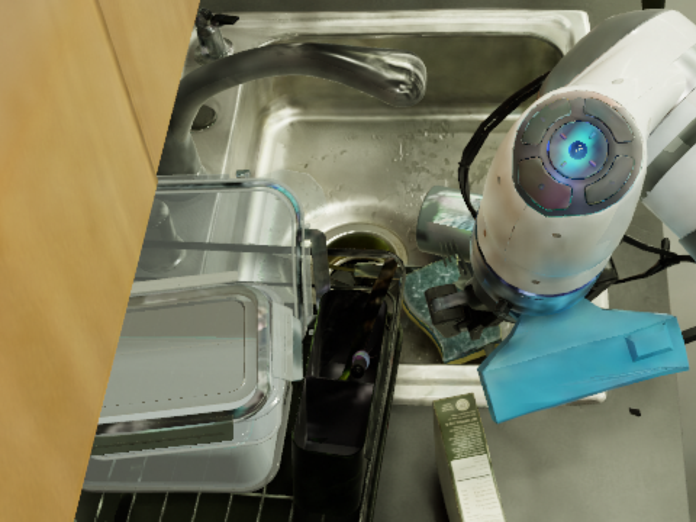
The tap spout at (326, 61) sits 115.1 cm from the camera.
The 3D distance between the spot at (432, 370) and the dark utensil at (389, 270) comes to 17.5 cm.
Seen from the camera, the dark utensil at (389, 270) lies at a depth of 101.2 cm.
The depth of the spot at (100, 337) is 54.8 cm.
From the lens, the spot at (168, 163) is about 128.7 cm away.
